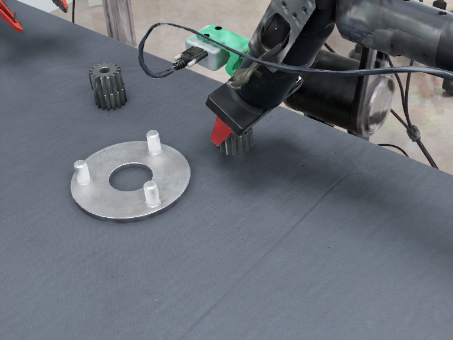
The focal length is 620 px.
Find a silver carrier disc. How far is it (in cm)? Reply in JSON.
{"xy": [124, 206], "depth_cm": 67.9}
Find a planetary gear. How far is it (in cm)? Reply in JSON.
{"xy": [104, 82], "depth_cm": 81.5}
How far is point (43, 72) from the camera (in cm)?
92.7
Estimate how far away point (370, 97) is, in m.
1.076
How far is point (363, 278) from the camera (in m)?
0.595
